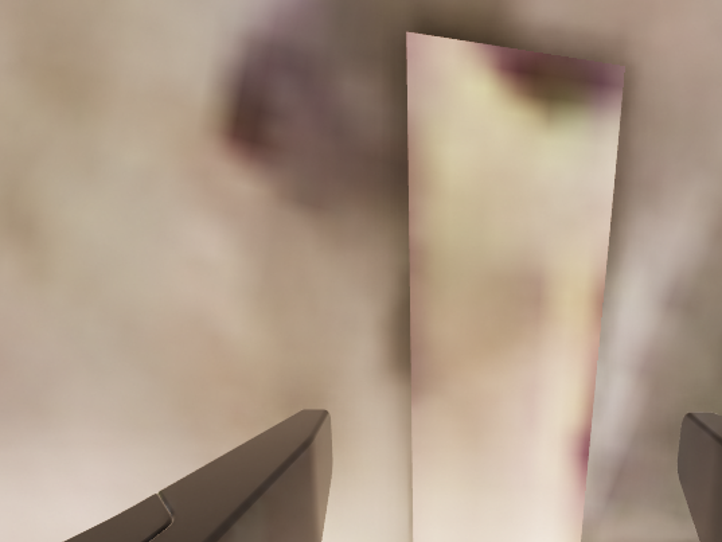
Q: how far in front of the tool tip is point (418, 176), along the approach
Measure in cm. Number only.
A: 0.8
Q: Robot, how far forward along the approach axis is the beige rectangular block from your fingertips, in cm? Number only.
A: 0.8
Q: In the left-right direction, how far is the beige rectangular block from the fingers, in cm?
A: left: 0.3
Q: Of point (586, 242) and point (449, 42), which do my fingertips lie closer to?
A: point (586, 242)
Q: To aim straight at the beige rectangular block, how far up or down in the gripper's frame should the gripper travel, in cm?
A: up: 2.5
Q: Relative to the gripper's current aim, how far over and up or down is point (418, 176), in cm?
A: left: 1.3, then up: 3.9
